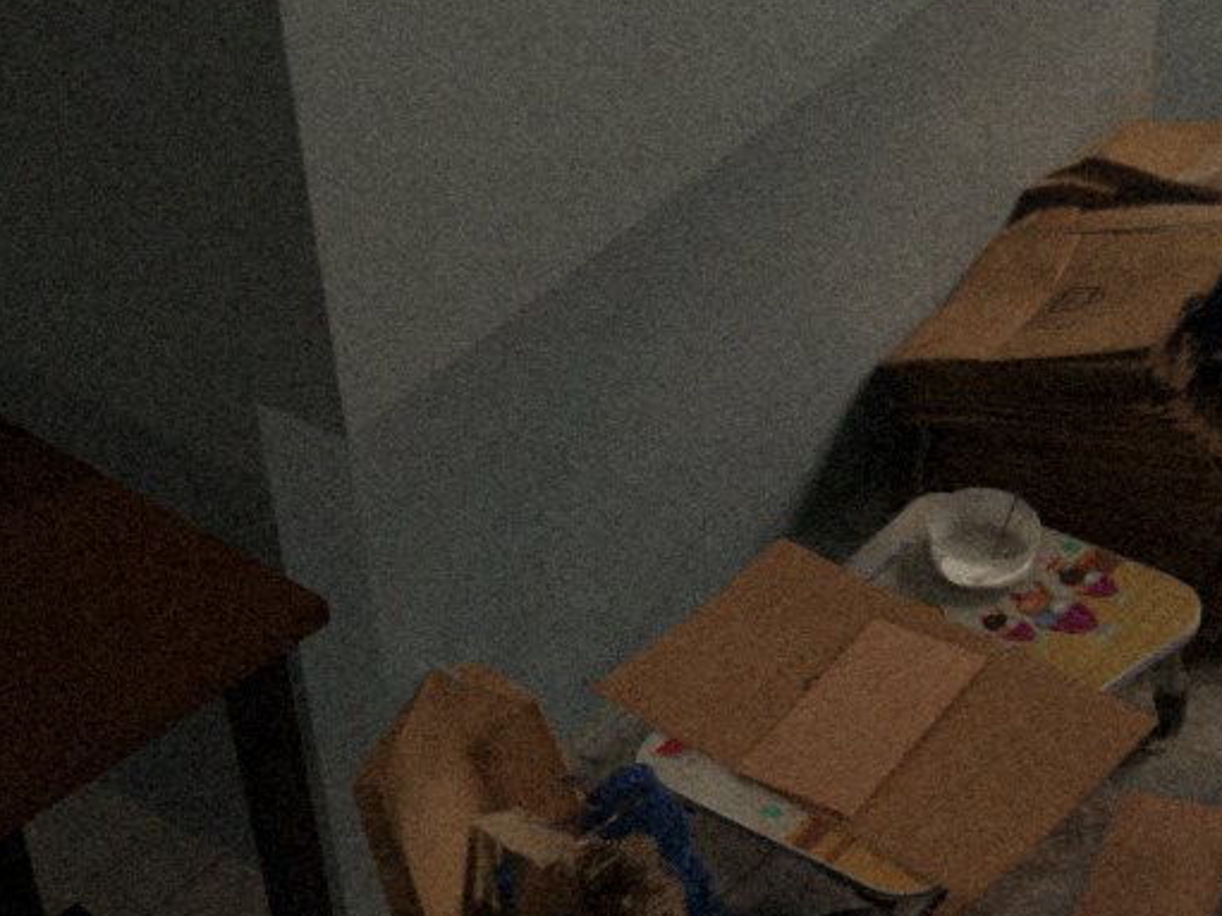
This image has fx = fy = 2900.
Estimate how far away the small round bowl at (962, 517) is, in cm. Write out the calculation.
True size ≈ 11.8 cm
Opposite edges: (928, 538), (1037, 538)
Size in pixels = 1037 − 928 = 109 px
Depth = focal length × true size / size in pixels = 2900 × 11.8 / 109 = 313.9 cm
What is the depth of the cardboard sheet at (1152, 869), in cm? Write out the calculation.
True size ≈ 13.2 cm
Opposite edges: (1100, 852), (1219, 892)
Size in pixels = √((1219 − 1100)² + (892 − 852)²) = 126 px
Depth = focal length × true size / size in pixels = 2900 × 13.2 / 126 = 303.8 cm
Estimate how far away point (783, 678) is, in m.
3.031
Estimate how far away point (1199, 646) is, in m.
3.340
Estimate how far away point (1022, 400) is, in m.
3.319
